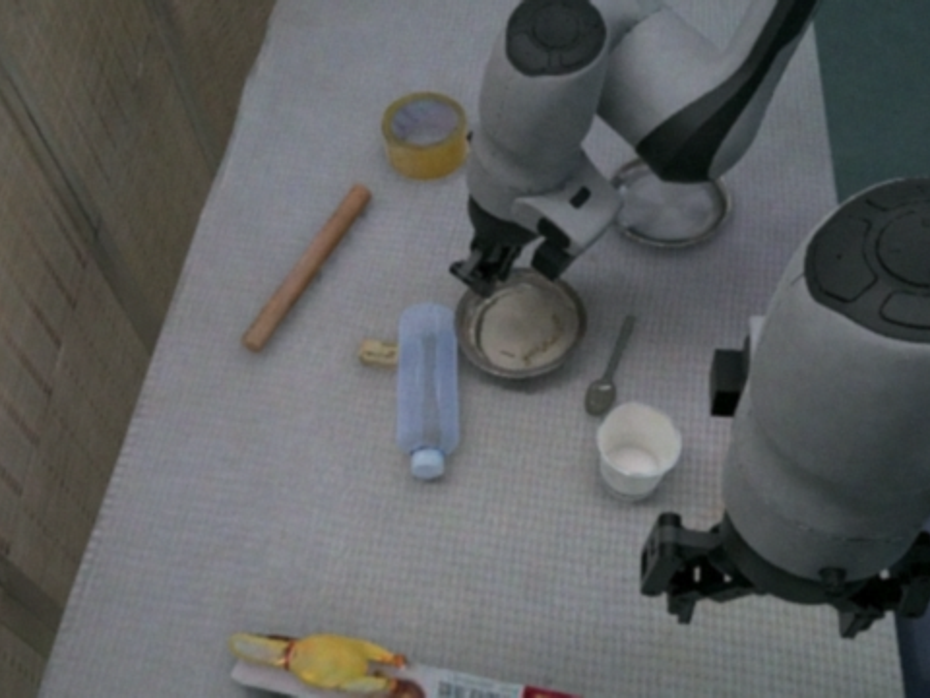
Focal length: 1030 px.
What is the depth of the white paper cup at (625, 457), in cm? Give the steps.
Real size: about 9.1 cm
Edge pixels: (604, 484), (664, 411)
Size in the image = sqrt((664 - 604)^2 + (484 - 411)^2) = 94 px
Distance = focal length * real size / size in the image = 1030 * 9.1 / 94 = 99.7 cm
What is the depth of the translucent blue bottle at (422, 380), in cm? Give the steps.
Real size: about 5.9 cm
Edge pixels: (397, 380), (457, 380)
Size in the image = 457 - 397 = 60 px
Distance = focal length * real size / size in the image = 1030 * 5.9 / 60 = 101.3 cm
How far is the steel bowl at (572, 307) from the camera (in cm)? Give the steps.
Real size: about 13.5 cm
Edge pixels: (464, 352), (578, 295)
Size in the image = sqrt((578 - 464)^2 + (352 - 295)^2) = 127 px
Distance = focal length * real size / size in the image = 1030 * 13.5 / 127 = 109.5 cm
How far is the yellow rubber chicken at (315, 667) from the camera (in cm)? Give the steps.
Real size: about 4.2 cm
Edge pixels: (314, 687), (319, 634)
Size in the image = sqrt((319 - 314)^2 + (687 - 634)^2) = 53 px
Distance = focal length * real size / size in the image = 1030 * 4.2 / 53 = 81.6 cm
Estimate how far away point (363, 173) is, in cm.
122.7
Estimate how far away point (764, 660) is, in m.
0.876
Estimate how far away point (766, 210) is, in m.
1.147
